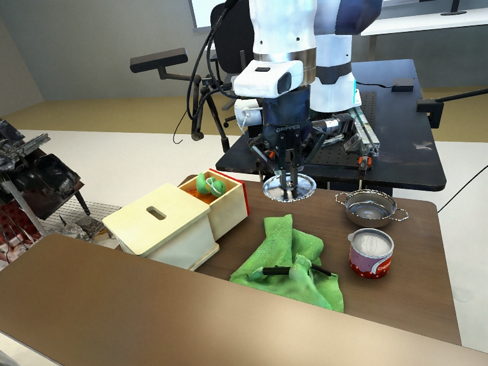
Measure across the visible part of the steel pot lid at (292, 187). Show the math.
True span ≈ 9.8 cm
Edge pixels: (262, 187), (316, 187)
Span in the image = 316 - 262 = 54 px
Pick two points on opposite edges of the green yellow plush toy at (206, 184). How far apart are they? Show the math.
True span ≈ 6.5 cm
Edge pixels: (196, 181), (225, 191)
Span in the image = √((225 - 196)² + (191 - 181)²) = 31 px
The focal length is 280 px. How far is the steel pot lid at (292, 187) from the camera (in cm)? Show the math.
Distance = focal length · true span / span in the image = 280 · 9.8 / 54 = 50.8 cm
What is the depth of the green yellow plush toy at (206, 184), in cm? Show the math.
Distance = focal length · true span / span in the image = 280 · 6.5 / 31 = 58.7 cm
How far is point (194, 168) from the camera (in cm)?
240.8
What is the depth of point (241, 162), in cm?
86.6
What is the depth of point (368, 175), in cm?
71.3
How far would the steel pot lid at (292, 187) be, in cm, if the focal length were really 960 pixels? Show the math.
Distance = focal length · true span / span in the image = 960 · 9.8 / 54 = 174.2 cm
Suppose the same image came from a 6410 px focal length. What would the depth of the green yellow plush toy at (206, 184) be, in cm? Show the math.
Distance = focal length · true span / span in the image = 6410 · 6.5 / 31 = 1344.0 cm
